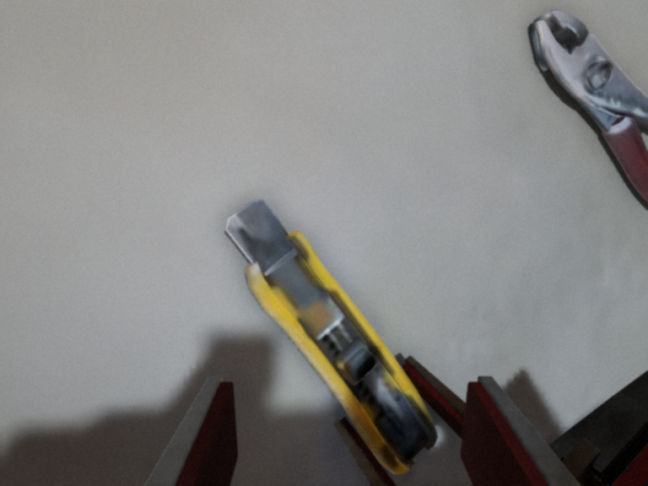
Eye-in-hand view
The red handled pliers at (590, 70) and the yellow utility knife at (344, 364): distance? Roughly is fine.
=> 8 inches
What is the distance between pixel (353, 308) and pixel (504, 477), measured point to point? Roughly is fine.
=> 4 inches
Which is further into the scene, the yellow utility knife at (344, 364) or the red handled pliers at (590, 70)?
=> The red handled pliers
Please identify which of pixel (398, 458) and pixel (506, 466) is nearest the camera.
=> Pixel (506, 466)
What's the distance from my viewpoint to pixel (353, 308)? Roughly is fine.
=> 7 inches
